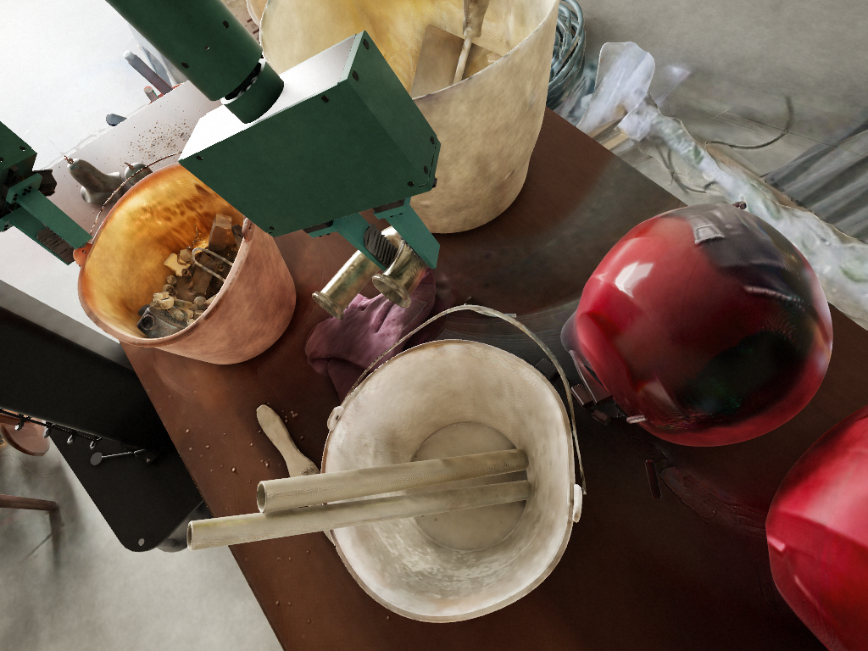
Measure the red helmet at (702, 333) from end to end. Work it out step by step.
Physical span: about 21.4 cm
Edge pixels: (627, 421), (785, 237)
Span in the image = sqrt((785 - 627)^2 + (421 - 237)^2) = 243 px
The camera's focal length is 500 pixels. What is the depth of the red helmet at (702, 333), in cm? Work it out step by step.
Distance = focal length * physical span / span in the image = 500 * 21.4 / 243 = 44.0 cm
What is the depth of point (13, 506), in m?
1.377
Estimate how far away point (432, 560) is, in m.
0.537
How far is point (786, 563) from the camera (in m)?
0.422
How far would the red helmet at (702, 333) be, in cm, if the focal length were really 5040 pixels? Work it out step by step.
Distance = focal length * physical span / span in the image = 5040 * 21.4 / 243 = 443.9 cm
